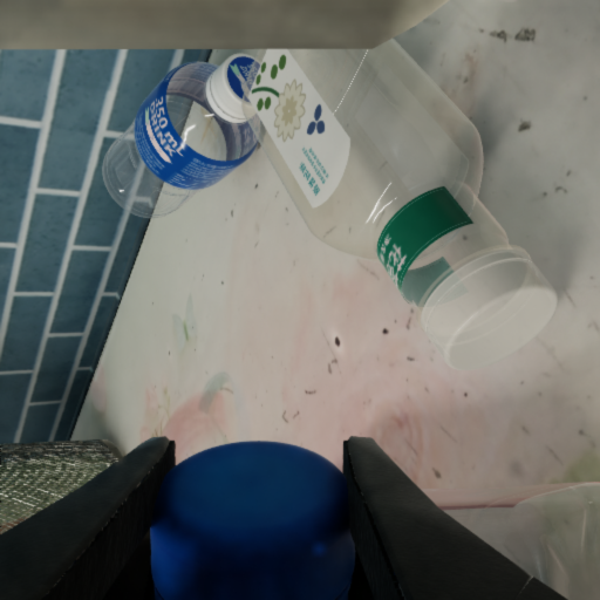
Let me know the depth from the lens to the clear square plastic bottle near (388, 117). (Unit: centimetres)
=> 22.0 centimetres
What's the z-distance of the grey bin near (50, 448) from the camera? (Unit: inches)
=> 23.3 inches
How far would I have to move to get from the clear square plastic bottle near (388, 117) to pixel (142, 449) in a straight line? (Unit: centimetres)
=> 15.5 centimetres
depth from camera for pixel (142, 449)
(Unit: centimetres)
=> 10.0 centimetres
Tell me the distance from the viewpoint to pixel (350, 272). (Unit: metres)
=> 0.321 metres
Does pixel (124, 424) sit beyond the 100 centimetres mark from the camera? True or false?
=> false
